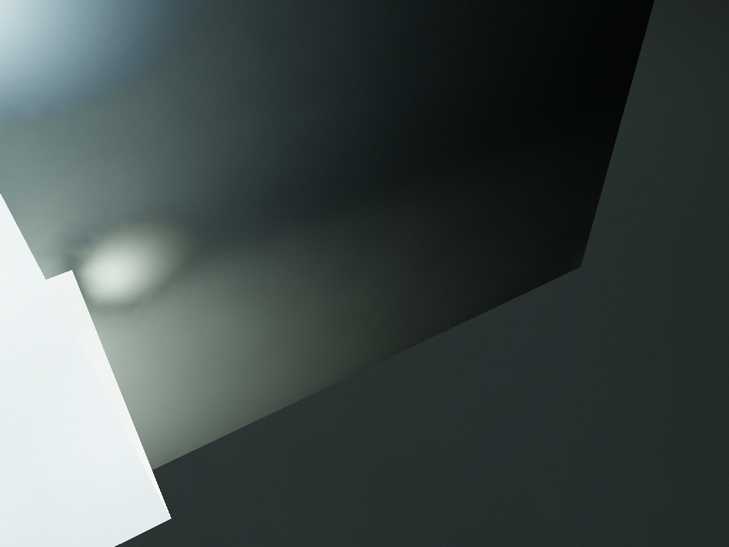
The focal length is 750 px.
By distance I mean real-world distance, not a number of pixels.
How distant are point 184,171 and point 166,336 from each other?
23.73 inches

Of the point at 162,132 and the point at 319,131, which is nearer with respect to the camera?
the point at 162,132

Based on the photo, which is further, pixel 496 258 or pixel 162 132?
pixel 496 258

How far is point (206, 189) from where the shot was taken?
6.480 feet

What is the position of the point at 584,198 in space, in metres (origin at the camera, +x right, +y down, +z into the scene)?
(0.862, -0.295, 2.934)

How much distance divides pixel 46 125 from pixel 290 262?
34.69 inches

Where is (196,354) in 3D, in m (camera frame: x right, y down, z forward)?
(-0.540, 0.259, 2.396)

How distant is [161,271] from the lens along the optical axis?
2086mm

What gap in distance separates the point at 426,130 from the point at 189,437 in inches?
54.11

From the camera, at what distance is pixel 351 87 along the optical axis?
1.989 metres

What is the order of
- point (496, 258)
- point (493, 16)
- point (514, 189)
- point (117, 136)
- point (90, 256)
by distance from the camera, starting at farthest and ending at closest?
point (496, 258)
point (514, 189)
point (493, 16)
point (90, 256)
point (117, 136)

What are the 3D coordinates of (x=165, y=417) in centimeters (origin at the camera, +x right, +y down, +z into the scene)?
(-67.5, 48.9, 253.5)

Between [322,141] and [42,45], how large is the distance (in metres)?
0.774

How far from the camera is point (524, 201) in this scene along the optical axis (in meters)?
2.745

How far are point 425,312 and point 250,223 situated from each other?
100.0cm

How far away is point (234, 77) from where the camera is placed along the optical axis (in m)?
1.794

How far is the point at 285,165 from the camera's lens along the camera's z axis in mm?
2057

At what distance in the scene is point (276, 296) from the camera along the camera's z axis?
240.5 cm

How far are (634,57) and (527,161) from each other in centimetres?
48.7

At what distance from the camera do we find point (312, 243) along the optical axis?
2.320m

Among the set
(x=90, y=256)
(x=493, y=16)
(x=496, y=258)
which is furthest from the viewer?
(x=496, y=258)

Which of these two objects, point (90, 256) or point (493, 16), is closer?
point (90, 256)

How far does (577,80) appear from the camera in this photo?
95.92 inches
